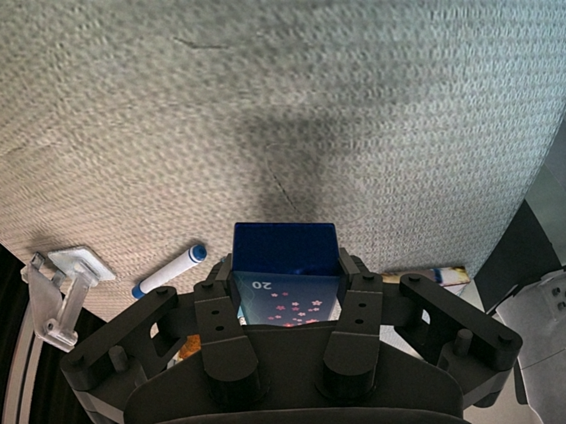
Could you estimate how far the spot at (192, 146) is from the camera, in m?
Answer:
0.163m.
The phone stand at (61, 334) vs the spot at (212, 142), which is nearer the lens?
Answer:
The spot at (212, 142).
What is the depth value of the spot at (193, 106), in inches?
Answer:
5.6in.
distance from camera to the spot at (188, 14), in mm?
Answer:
105mm.
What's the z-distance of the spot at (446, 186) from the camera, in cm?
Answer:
19.3cm.
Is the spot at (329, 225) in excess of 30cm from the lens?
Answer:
No.
